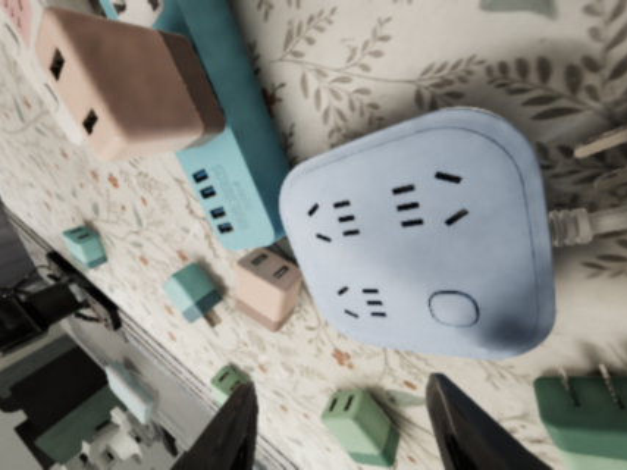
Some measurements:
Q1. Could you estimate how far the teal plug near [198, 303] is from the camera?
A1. approx. 22.4 cm

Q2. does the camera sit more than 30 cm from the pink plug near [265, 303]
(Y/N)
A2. N

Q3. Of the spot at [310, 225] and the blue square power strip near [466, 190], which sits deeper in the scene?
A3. the spot at [310, 225]

